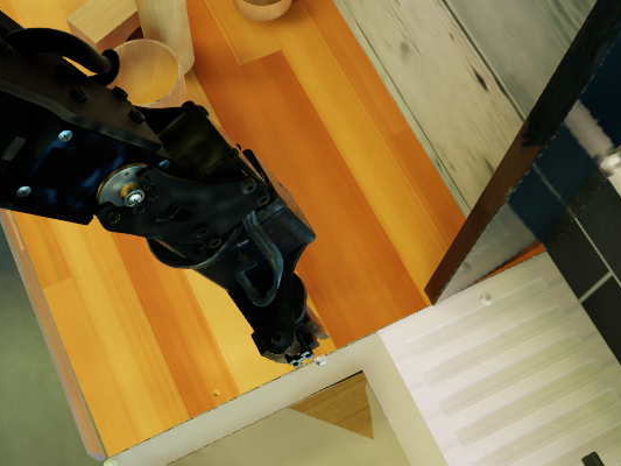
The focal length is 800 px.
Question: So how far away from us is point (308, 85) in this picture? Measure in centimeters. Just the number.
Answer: 52.5

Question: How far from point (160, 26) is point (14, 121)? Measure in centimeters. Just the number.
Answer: 27.3

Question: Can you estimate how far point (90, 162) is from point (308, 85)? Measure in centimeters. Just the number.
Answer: 30.4

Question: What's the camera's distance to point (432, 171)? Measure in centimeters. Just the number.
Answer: 50.4

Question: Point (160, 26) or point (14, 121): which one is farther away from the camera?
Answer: point (160, 26)

